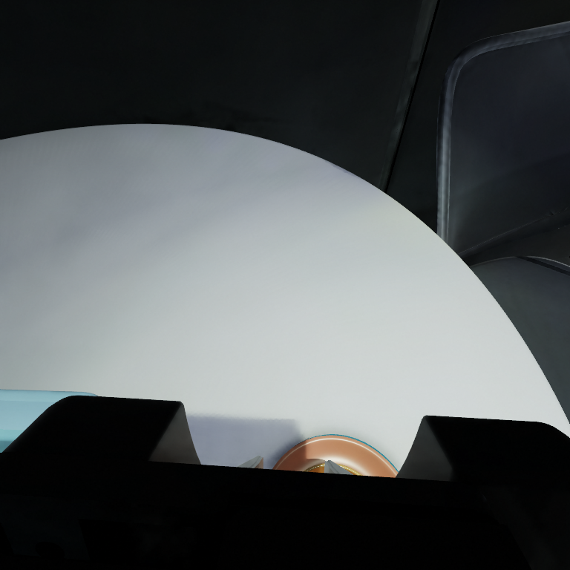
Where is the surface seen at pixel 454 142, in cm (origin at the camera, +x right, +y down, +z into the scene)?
(20.0, -16.9, 38.8)

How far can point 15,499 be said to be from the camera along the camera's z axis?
0.112 ft

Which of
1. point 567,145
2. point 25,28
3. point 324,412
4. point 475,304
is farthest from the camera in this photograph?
point 25,28

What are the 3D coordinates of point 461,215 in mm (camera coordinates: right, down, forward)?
(229, -90, 425)

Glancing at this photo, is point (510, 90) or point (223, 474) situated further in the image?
point (510, 90)

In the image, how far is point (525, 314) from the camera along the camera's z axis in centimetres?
62.7

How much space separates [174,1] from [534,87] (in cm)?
68.5

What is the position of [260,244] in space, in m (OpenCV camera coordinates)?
(-0.027, -0.045, 0.364)

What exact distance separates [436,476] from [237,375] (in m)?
0.239

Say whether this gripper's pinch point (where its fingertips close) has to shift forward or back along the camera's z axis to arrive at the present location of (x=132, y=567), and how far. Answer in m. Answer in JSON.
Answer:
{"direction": "back", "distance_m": 0.112}

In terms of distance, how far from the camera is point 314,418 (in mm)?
249

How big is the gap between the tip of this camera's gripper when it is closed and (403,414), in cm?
13.6

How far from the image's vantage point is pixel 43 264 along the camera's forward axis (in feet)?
1.143

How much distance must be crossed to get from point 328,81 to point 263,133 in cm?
21.2

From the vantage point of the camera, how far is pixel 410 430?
0.243 m

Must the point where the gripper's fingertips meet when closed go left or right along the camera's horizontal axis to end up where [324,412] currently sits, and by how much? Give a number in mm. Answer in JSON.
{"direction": "right", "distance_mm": 27}

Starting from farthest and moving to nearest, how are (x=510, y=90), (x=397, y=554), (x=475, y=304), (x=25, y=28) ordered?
(x=25, y=28)
(x=510, y=90)
(x=475, y=304)
(x=397, y=554)

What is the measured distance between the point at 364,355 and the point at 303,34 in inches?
30.79

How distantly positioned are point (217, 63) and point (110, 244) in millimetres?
622

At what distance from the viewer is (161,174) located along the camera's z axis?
1.477 ft

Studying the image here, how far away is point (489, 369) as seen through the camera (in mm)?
272

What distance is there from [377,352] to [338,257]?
0.375ft

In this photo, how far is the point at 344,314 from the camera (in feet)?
1.004

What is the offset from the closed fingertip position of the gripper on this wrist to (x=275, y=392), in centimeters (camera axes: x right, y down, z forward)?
(-1.1, 0.5, 11.5)

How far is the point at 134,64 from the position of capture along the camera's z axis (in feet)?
2.453

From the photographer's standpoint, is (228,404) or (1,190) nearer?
(228,404)

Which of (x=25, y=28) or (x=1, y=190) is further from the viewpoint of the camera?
(x=25, y=28)
